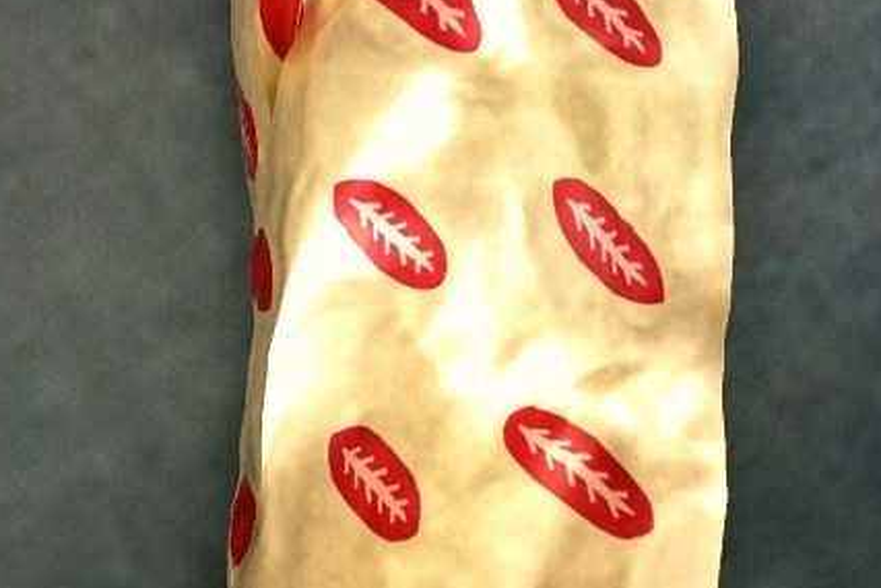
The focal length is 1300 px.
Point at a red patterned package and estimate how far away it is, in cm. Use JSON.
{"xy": [461, 166], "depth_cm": 18.1}
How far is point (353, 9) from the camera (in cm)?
18.7
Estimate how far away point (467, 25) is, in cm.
18.3
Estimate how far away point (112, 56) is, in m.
0.223
